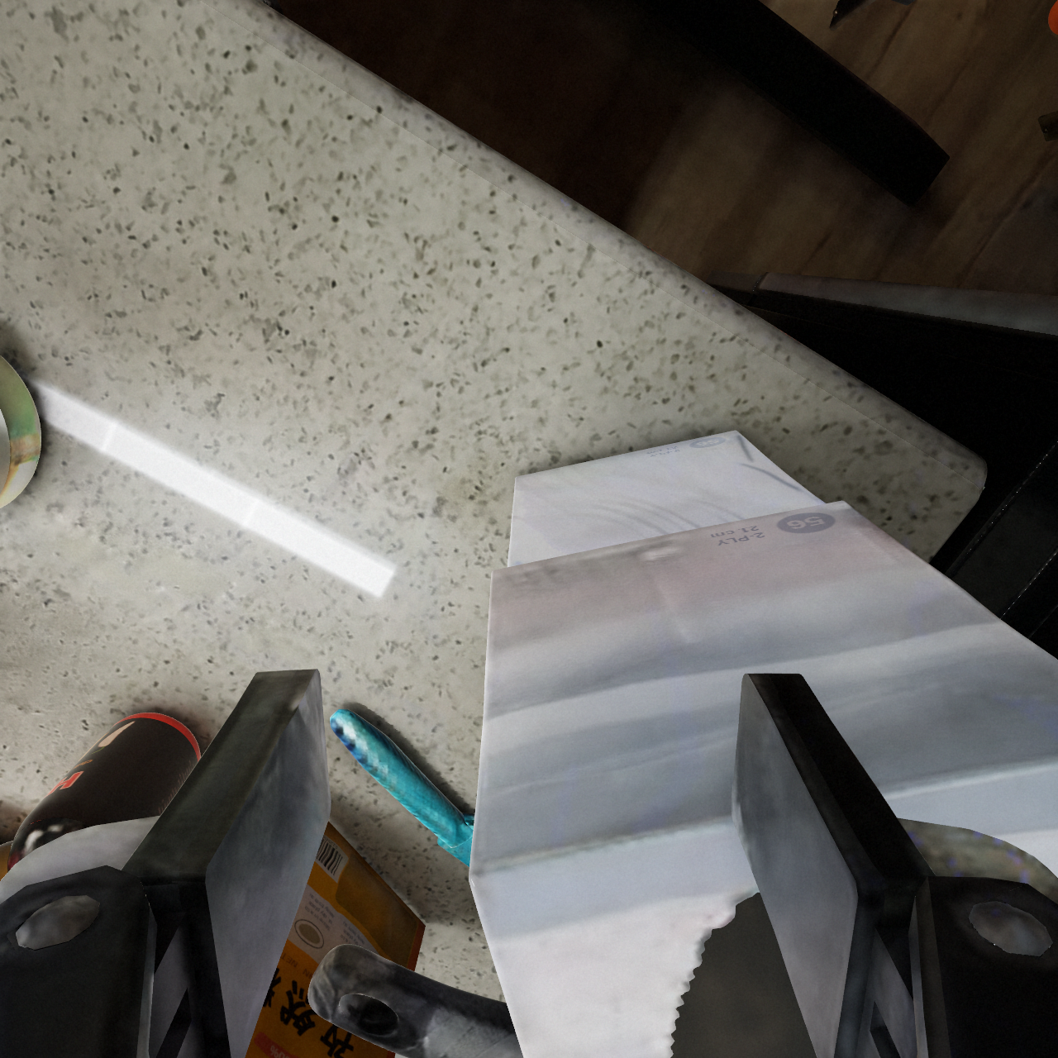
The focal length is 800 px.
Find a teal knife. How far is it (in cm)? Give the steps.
Pixel: (365, 744)
Endpoints: (335, 711), (465, 841)
Apparent size = sqrt((465 - 335)^2 + (841 - 711)^2) = 184 px
Actual size: about 10.0 cm
Distance from the camera = focal length * actual size / apparent size = 800 * 10.0 / 184 = 43.5 cm
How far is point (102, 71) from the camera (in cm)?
31.7
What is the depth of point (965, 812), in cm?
12.4
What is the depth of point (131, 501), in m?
0.374
